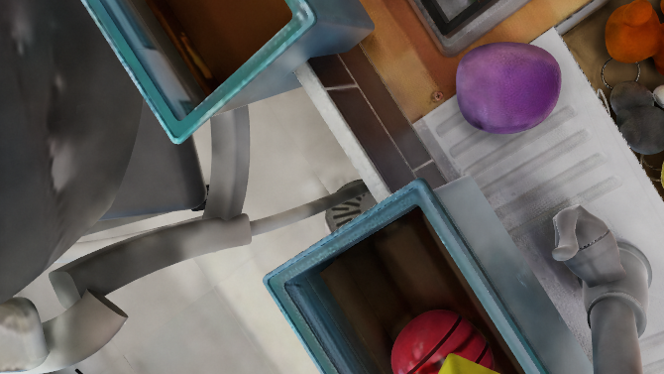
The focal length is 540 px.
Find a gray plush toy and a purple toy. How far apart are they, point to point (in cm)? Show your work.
Gray plush toy: pixel (637, 118), depth ≈ 38.7 cm
Purple toy: pixel (488, 103), depth ≈ 32.0 cm
Gap across the image ≈ 11.9 cm
Depth gap = 38.7 - 32.0 = 6.7 cm
Distance = √(gap across the image² + depth gap²) = √(11.9² + 6.7²) = 13.7 cm
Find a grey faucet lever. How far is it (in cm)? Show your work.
Location: (590, 254)
Edge pixels: (571, 206), (595, 286)
Size in pixels = √((595 - 571)² + (286 - 206)²) = 84 px
Physical size ≈ 4.9 cm
Distance = focal length × physical size / size in pixels = 540 × 4.9 / 84 = 31.5 cm
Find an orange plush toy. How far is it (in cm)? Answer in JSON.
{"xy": [639, 21], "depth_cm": 36.4}
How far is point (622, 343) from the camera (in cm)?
25.6
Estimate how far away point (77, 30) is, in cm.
41.2
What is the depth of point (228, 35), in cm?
28.7
